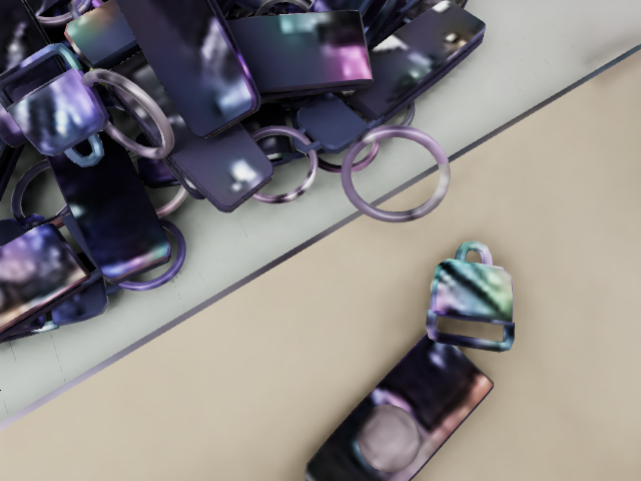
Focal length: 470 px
how far away is the dark strap clip seen at (215, 77) from the camera in this shot
A: 36.5 cm
B: 68.0 cm
C: 10.5 cm
D: 19.6 cm
Answer: C
Point (114, 40) is how far from the dark strap clip seen at (215, 77)?
A: 3.5 cm
B: 2.2 cm
Answer: A
How long would a straight line from point (130, 226) to point (302, 275) be?
A: 2.8 cm
B: 4.7 cm
Answer: B
From the camera, how far is point (94, 100)?
A: 34.8 cm
B: 19.1 cm
C: 10.5 cm
Answer: C
Is it more than 6 cm from the camera to point (302, 275)?
A: No
B: Yes
Answer: B
Say whether point (114, 40) is located less than 30 cm from the camera that shot this.
A: No
B: Yes
Answer: B
